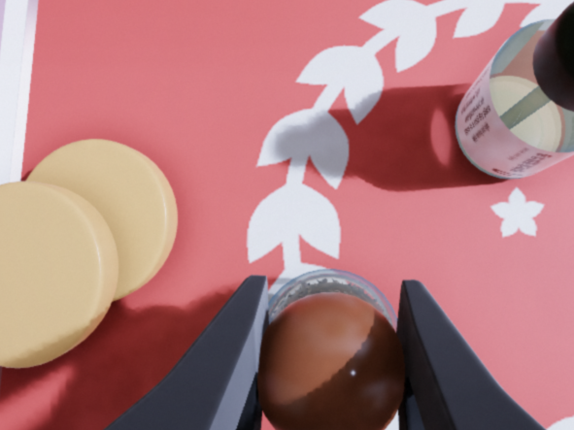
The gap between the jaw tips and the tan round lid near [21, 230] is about 7.2 cm.
